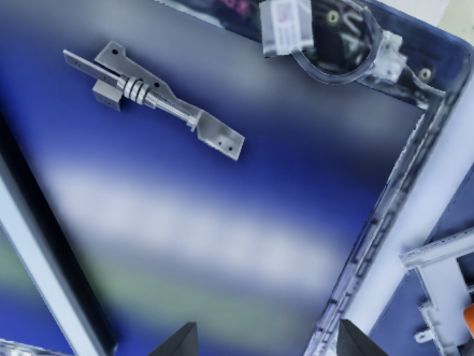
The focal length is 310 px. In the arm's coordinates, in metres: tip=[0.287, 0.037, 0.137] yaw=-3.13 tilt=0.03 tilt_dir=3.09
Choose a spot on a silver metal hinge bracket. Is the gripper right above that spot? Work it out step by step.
Silver metal hinge bracket: at (217, 131)
Spot straight below the gripper: (268, 242)
Gap right in the image: about -0.024 m
Gap up in the image: about 0.059 m
Image right, in the arm's axes = (cos(yaw), sin(yaw)) = (cos(-3.13), sin(-3.13)) = (-1.000, -0.012)
Image up, in the arm's axes = (-sin(yaw), cos(yaw)) = (0.012, -1.000)
Move = gap right * image right + gap up * image up = -0.024 * (-1.000, -0.012) + 0.059 * (0.012, -1.000) = (0.025, -0.059) m
Goal = tip + move = (0.287, 0.037) + (0.025, -0.059) = (0.312, -0.022) m
Length of the move = sqrt(0.025^2 + (-0.059)^2) = 0.064 m
Lined up (within 0.02 m)? 0.064 >= 0.02, so no
